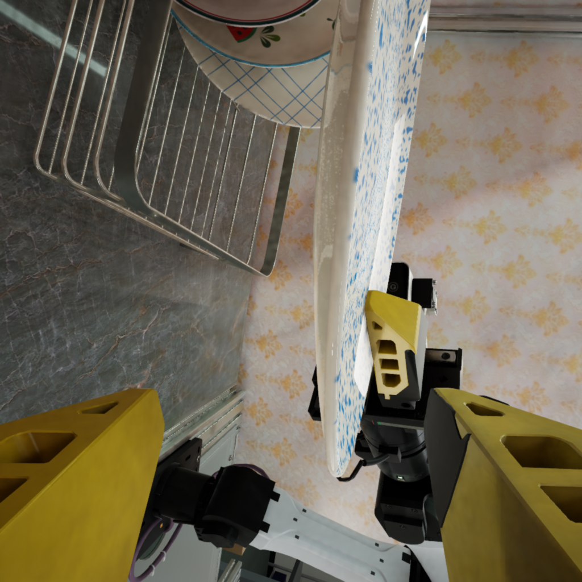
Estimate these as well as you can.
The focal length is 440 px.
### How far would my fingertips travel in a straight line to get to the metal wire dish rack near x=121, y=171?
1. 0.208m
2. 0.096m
1.

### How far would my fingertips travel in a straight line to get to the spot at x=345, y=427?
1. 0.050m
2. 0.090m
2.

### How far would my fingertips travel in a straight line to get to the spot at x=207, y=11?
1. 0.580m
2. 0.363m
2.

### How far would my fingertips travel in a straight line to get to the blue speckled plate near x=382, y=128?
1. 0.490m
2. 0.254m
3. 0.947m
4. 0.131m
4.

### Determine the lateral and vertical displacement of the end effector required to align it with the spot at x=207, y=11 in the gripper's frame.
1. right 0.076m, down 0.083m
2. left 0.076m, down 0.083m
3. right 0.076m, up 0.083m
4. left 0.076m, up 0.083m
4.

